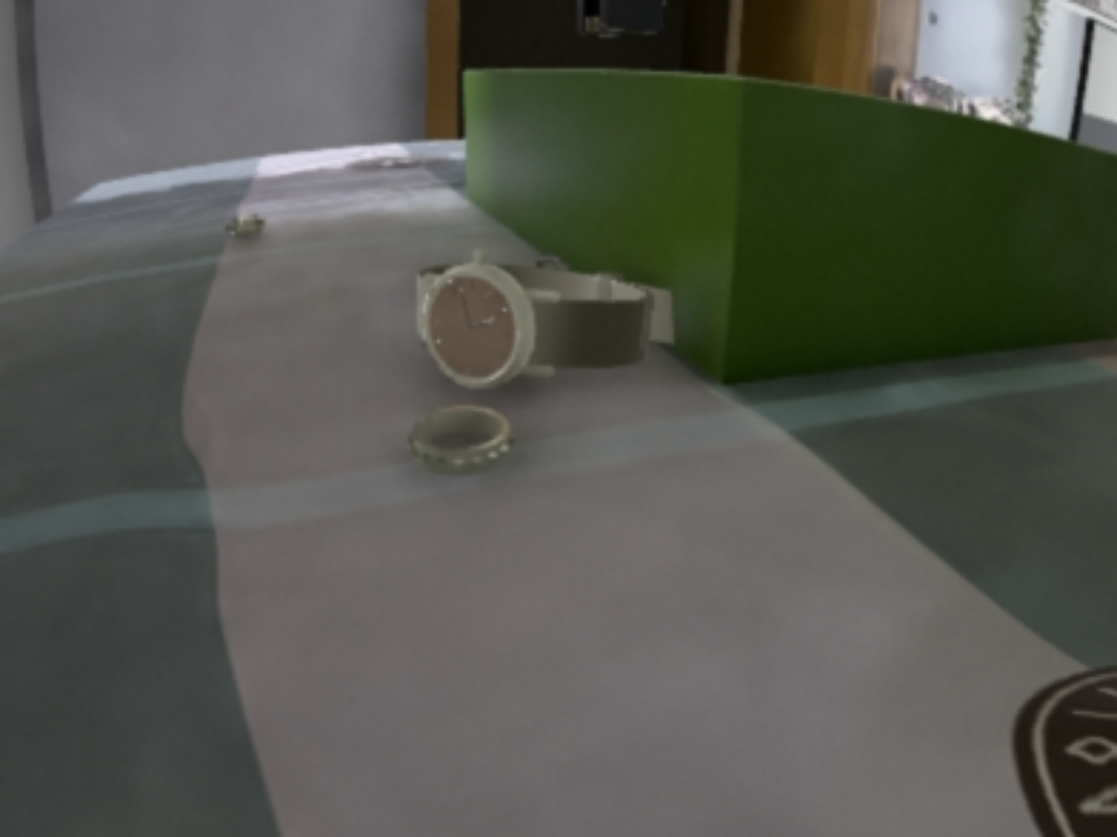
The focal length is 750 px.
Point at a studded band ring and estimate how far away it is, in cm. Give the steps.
Position in the image: (447, 424)
Edge pixels: (409, 441), (513, 441)
Size in pixels = 513 − 409 = 104 px
Real size ≈ 2.1 cm
Distance = focal length × real size / size in pixels = 750 × 2.1 / 104 = 15.1 cm
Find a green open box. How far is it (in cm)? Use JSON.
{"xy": [732, 229], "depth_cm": 16.7}
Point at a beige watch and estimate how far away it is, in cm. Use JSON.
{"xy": [512, 312], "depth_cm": 16.6}
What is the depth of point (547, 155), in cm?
27.1
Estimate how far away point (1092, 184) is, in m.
0.209
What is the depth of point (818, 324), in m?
0.189
